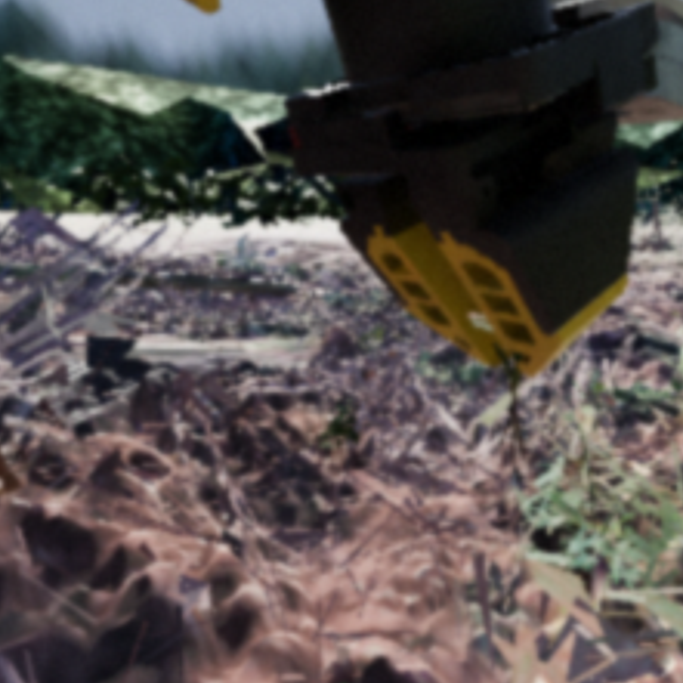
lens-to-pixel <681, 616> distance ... 0.167 m
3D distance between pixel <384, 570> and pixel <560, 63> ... 0.218 m
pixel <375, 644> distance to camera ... 0.208 m
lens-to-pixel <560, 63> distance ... 0.114 m
